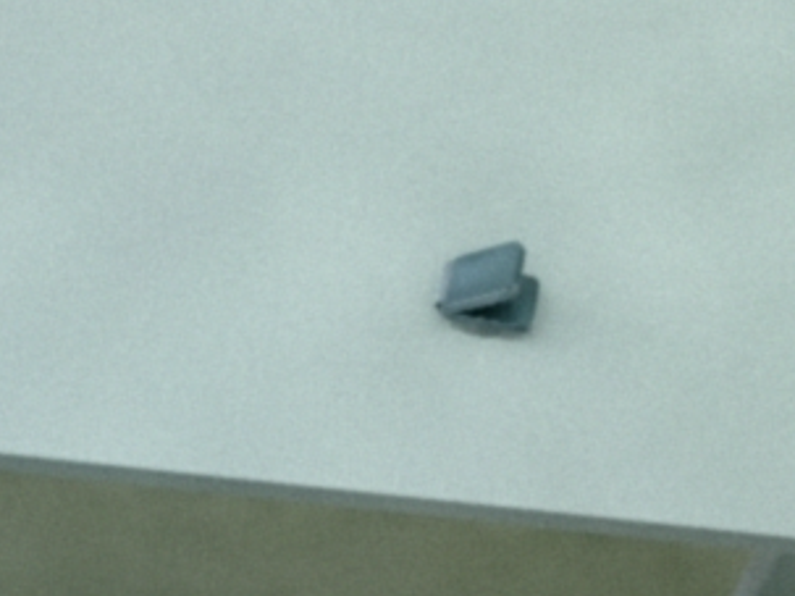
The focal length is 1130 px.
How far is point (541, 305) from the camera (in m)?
0.826
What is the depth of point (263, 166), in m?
0.896
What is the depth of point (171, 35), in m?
0.990
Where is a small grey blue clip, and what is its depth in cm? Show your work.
Position in the image: (497, 303)
Edges: (441, 274), (540, 291)
Size in the image = sqrt((540 - 441)^2 + (291 - 274)^2) = 100 px
Real size: about 7.3 cm
Distance = focal length * real size / size in the image = 1130 * 7.3 / 100 = 82.5 cm
